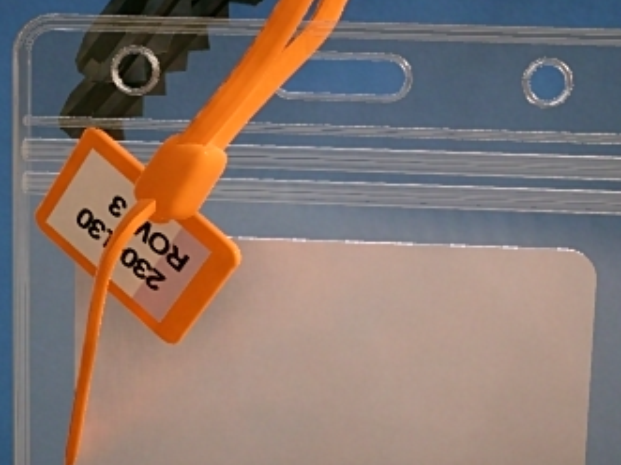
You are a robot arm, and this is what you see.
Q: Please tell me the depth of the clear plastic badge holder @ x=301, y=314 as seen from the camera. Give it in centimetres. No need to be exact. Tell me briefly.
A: The clear plastic badge holder @ x=301, y=314 is at a depth of 11 cm.
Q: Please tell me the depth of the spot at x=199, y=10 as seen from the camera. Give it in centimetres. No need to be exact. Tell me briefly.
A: The spot at x=199, y=10 is at a depth of 11 cm.
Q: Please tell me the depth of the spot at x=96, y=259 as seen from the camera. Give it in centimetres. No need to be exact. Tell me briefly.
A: The spot at x=96, y=259 is at a depth of 10 cm.
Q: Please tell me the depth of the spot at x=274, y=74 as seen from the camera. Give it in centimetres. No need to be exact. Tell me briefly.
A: The spot at x=274, y=74 is at a depth of 10 cm.
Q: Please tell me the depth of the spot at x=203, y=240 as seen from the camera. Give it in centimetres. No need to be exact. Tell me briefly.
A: The spot at x=203, y=240 is at a depth of 9 cm.
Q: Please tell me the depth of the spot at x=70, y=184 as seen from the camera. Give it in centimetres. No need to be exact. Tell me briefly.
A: The spot at x=70, y=184 is at a depth of 10 cm.
